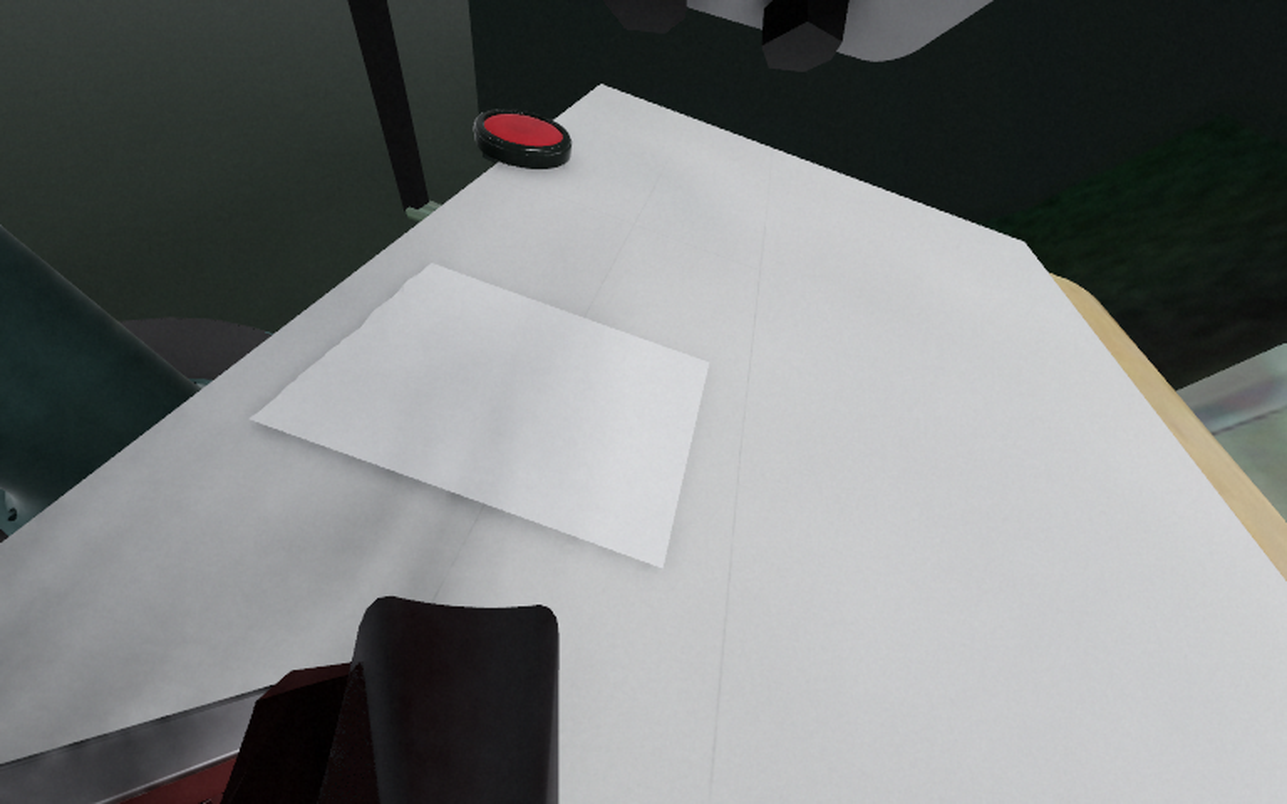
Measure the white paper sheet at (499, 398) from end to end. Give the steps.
Physical span ~ 14.7 cm
Endpoints: (342, 341), (685, 465)
Span in the image = sqrt((685 - 342)**2 + (465 - 341)**2) = 365 px
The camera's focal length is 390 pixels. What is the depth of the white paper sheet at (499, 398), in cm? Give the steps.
Depth = focal length * physical span / span in the image = 390 * 14.7 / 365 = 15.7 cm
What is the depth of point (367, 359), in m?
0.153
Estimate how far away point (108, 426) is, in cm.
39.0
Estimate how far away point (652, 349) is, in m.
0.193
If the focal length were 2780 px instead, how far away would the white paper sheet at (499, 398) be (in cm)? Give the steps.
Depth = focal length * physical span / span in the image = 2780 * 14.7 / 365 = 112.0 cm
